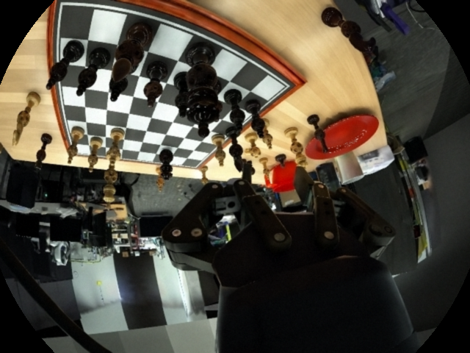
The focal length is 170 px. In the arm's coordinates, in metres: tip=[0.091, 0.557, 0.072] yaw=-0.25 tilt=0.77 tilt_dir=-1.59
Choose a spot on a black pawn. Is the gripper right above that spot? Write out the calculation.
Black pawn: pixel (251, 106)
Going straight down, the gripper lands at: (244, 77)
Gap right in the image ≈ 0.010 m
Gap up in the image ≈ -0.052 m
Image right, in the arm's axes = (cos(yaw), sin(yaw)) = (cos(-0.25), sin(-0.25)) = (0.969, -0.247)
Image up, in the arm's axes = (-sin(yaw), cos(yaw)) = (0.247, 0.969)
Move = gap right × image right + gap up × image up = 0.010 × (0.969, -0.247) + (-0.052) × (0.247, 0.969) = (-0.003, -0.053) m
New position = tip + move = (0.091, 0.557) + (-0.003, -0.053) = (0.088, 0.504) m
Distance to move = √((-0.003)² + (-0.053)²) = 0.053 m
Lined up (within 0.02 m)? 0.053 ≥ 0.02, so no
